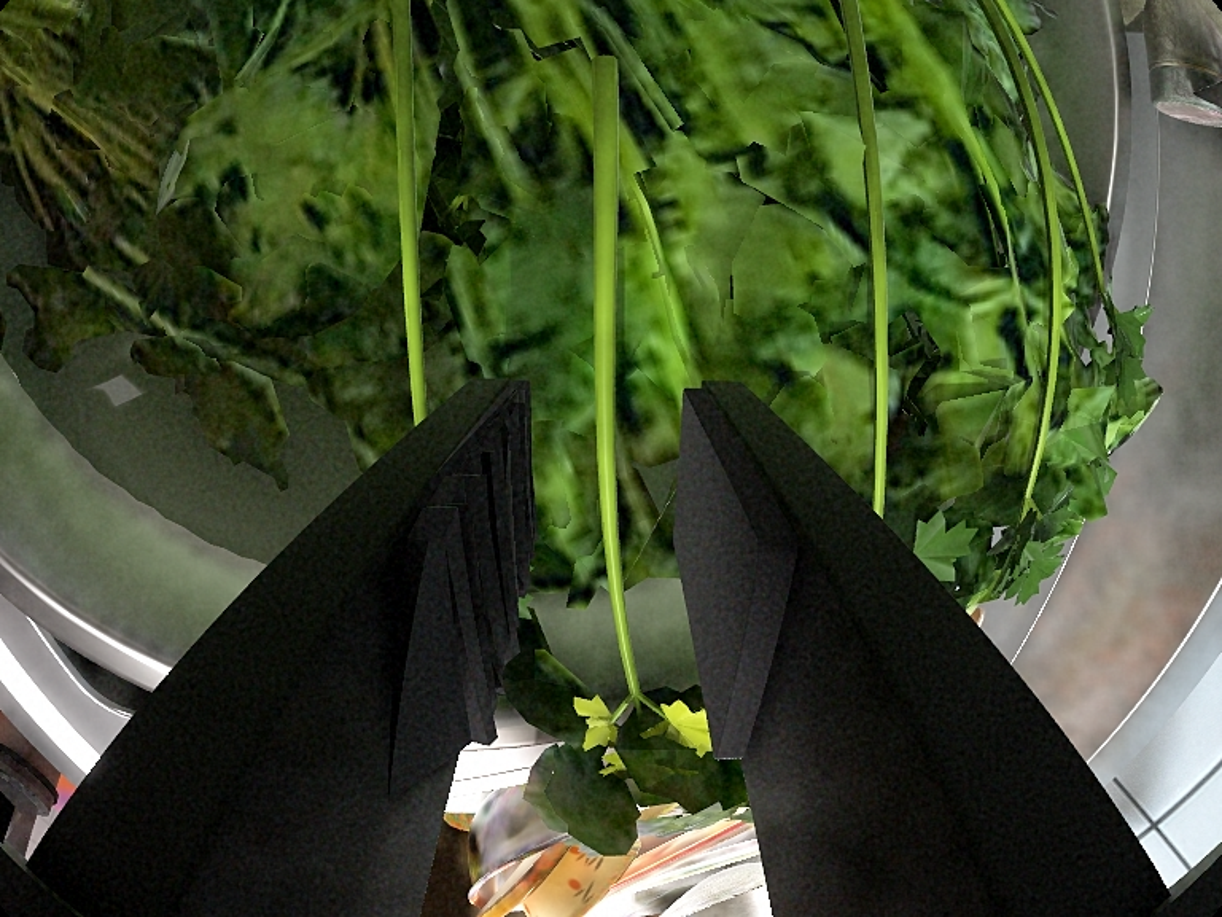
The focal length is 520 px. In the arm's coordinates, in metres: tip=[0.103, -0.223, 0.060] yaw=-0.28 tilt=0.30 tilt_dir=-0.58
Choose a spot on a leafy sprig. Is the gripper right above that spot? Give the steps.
Leafy sprig: pixel (603, 67)
Spot straight below the gripper: (575, 417)
Offset right in the picture ≈ 0.003 m
Offset up in the picture ≈ 0.064 m
Picture right, in the arm's axes = (cos(yaw), sin(yaw)) = (cos(-0.28), sin(-0.28)) = (0.961, -0.276)
Picture up, in the arm's axes = (-sin(yaw), cos(yaw)) = (0.276, 0.961)
Move = offset right × picture right + offset up × picture up = 0.003 × (0.961, -0.276) + 0.064 × (0.276, 0.961) = (0.021, 0.061) m
Goal = tip + move = (0.103, -0.223) + (0.021, 0.061) = (0.124, -0.162) m
Length of the move = √(0.021² + 0.061²) = 0.065 m
Lined up (within 0.02 m)? 0.065 ≥ 0.02, so no
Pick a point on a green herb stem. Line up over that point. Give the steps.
Green herb stem: pixel (406, 156)
Spot straight below the gripper: (575, 417)
Offset right in the picture ≈ -0.029 m
Offset up in the picture ≈ 0.051 m
Picture right, in the arm's axes = (cos(yaw), sin(yaw)) = (cos(-0.28), sin(-0.28)) = (0.961, -0.276)
Picture up, in the arm's axes = (-sin(yaw), cos(yaw)) = (0.276, 0.961)
Move = offset right × picture right + offset up × picture up = -0.029 × (0.961, -0.276) + 0.051 × (0.276, 0.961) = (-0.014, 0.057) m
Goal = tip + move = (0.103, -0.223) + (-0.014, 0.057) = (0.089, -0.166) m
Length of the move = √((-0.014)² + 0.057²) = 0.059 m
Lined up before moving (within 0.02 m)? 0.059 ≥ 0.02, so no
